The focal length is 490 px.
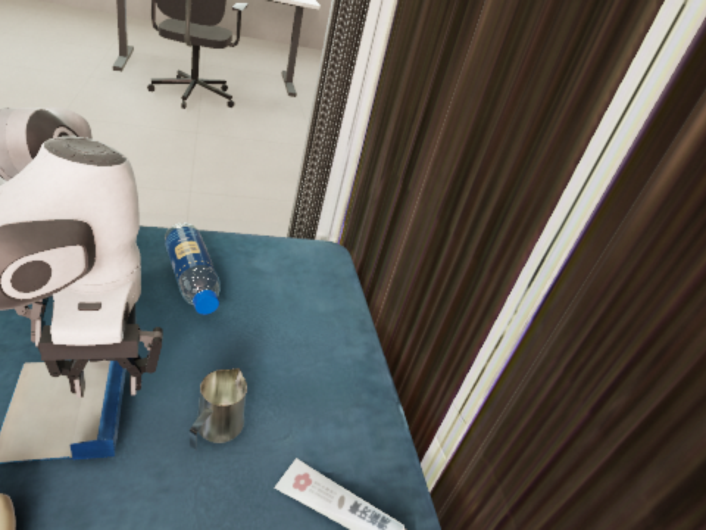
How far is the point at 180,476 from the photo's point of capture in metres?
0.60

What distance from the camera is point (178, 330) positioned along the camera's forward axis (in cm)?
79.9

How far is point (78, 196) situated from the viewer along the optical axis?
1.381 feet

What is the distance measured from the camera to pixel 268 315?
87.7 cm

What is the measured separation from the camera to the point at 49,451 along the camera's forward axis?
587mm

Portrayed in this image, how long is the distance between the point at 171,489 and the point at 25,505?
0.513 feet

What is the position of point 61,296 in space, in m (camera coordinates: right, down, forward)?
(-0.294, 0.032, 0.476)

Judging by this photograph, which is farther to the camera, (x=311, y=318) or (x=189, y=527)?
(x=311, y=318)

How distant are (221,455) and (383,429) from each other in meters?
0.24

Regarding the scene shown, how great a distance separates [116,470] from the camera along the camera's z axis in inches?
23.30

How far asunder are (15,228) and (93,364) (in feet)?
1.25

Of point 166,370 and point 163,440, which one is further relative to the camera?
point 166,370

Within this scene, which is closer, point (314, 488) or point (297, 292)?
point (314, 488)

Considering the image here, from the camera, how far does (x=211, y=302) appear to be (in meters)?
0.81

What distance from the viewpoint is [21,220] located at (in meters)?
0.39

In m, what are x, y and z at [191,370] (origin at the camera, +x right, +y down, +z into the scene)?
(-0.250, 0.162, 0.740)

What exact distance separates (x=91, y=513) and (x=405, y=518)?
378 millimetres
